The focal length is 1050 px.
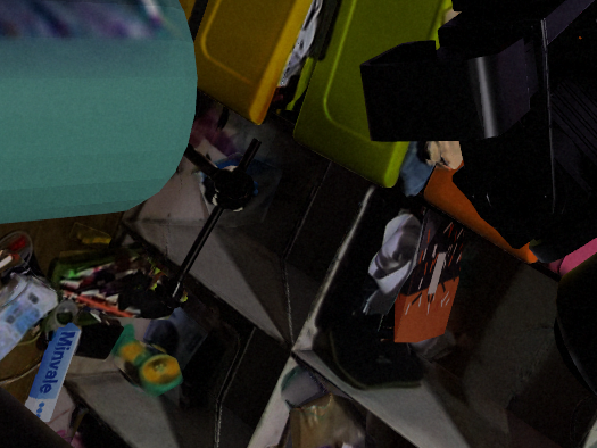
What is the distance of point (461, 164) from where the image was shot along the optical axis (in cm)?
124.2

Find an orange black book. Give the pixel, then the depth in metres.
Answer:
(415, 321), 1.493 metres

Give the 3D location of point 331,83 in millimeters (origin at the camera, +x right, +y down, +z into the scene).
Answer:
(39, -168, 1263)

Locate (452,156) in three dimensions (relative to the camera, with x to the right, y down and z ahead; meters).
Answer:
(0.172, -0.076, 1.199)

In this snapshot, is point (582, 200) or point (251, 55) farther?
point (251, 55)

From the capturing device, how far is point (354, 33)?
123.7 centimetres

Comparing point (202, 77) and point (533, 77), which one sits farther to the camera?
point (202, 77)

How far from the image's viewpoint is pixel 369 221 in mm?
1452

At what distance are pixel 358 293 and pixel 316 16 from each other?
0.411m

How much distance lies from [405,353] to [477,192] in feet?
4.129

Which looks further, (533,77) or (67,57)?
(533,77)

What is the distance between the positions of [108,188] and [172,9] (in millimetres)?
35

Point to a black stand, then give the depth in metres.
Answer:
[241, 187], 1.490 metres

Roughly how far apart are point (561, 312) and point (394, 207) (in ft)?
3.213

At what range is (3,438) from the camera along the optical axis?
0.371m

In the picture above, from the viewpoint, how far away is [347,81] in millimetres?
1250

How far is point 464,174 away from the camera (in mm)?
453

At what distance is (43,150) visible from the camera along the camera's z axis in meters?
0.177

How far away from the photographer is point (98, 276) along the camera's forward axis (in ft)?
5.496
